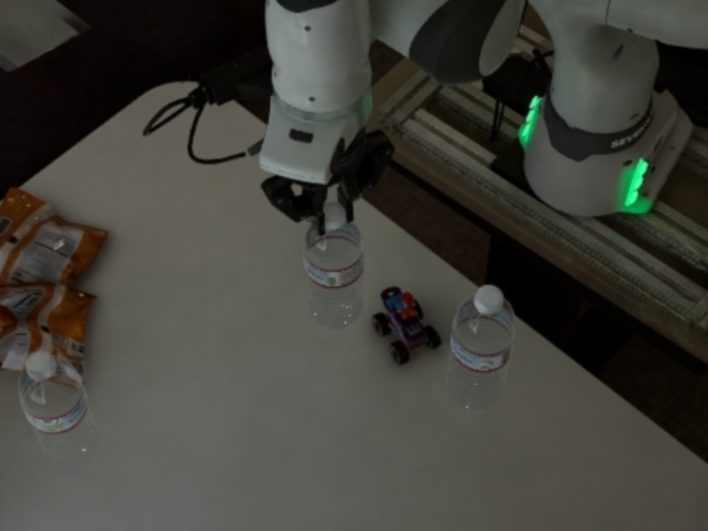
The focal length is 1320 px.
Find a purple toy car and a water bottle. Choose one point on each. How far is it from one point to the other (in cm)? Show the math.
Purple toy car: pixel (412, 324), depth ≈ 145.7 cm
Water bottle: pixel (489, 341), depth ≈ 131.3 cm
Difference across the image ≈ 6.0 cm
Depth difference = 145.7 - 131.3 = 14.4 cm
Total distance = sqrt(difference across the image^2 + depth difference^2) = sqrt(6.0^2 + 14.4^2) = 15.6 cm
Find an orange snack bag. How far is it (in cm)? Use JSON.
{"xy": [30, 317], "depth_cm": 148.8}
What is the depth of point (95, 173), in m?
1.657
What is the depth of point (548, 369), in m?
1.465
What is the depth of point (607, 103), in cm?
143.1
